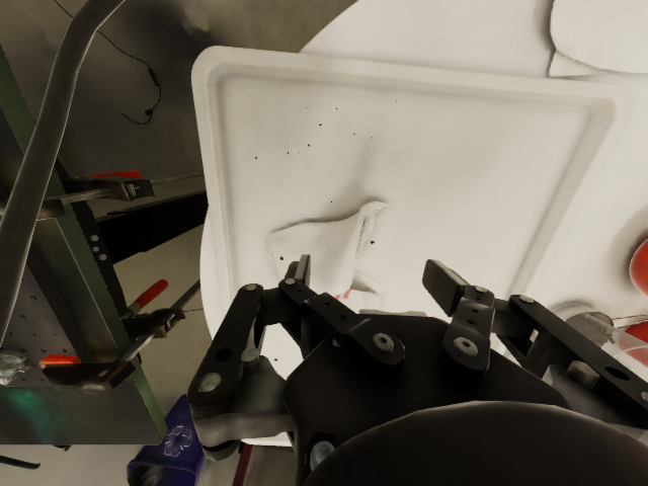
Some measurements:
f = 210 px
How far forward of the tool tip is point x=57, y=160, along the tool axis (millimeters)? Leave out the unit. 124
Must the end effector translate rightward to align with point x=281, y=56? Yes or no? No.
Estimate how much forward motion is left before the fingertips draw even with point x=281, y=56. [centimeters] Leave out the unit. 10.2
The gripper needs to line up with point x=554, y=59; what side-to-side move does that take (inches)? right: 8.2
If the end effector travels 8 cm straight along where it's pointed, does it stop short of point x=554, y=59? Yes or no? Yes.
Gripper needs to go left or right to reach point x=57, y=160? left
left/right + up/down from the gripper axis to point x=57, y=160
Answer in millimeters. left: 364, up: 76
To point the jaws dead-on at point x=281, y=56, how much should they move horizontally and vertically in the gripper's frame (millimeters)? left: 74, up: 169
